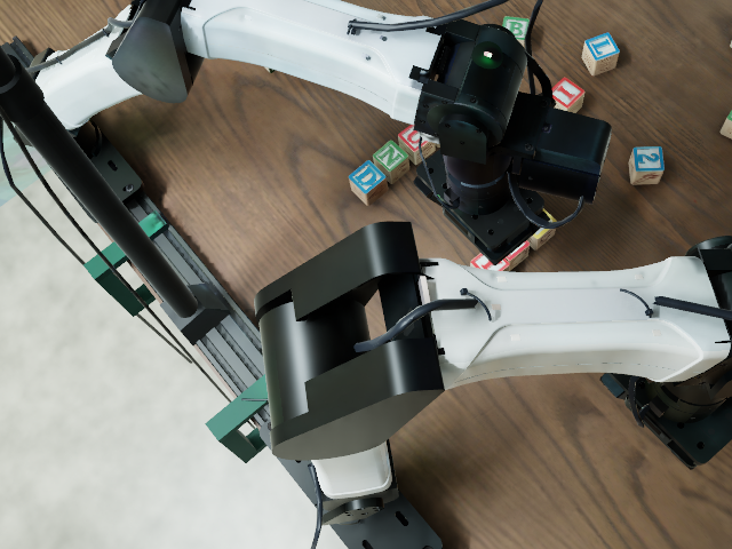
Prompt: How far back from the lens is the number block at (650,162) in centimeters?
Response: 97cm.

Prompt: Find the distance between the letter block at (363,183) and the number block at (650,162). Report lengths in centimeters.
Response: 30cm.

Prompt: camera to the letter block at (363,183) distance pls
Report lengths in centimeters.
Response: 99cm.

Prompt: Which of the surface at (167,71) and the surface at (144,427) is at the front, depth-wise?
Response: The surface at (167,71).

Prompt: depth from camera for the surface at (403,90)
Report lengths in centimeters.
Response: 63cm.

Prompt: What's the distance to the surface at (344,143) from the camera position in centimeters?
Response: 105cm.

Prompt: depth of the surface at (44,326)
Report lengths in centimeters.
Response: 182cm.

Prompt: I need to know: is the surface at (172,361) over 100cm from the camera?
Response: Yes.

